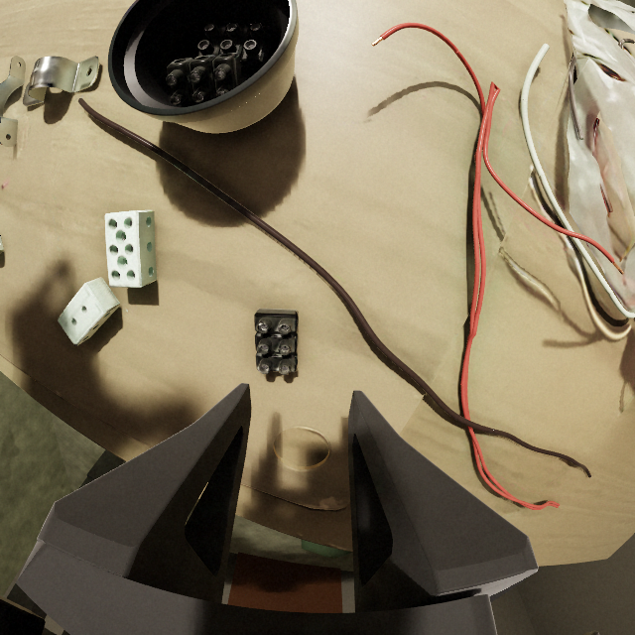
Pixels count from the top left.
The real-world distance between the white block at pixel (134, 246) and the metal clamp at pixel (62, 75) is approximately 5 in.
The estimated depth of the dark wire at pixel (182, 168) from the camera is 5 in.
The metal clamp at pixel (62, 75) lies at roughly 4 in from the camera.
The camera sees the white block at pixel (134, 246) at a depth of 5 in.
The photo places the black terminal block at pixel (281, 323) at a depth of 6 in.
The estimated depth of pixel (287, 306) from the camera is 6 in.
Along the camera's viewing axis, pixel (241, 182) is 6 in out.
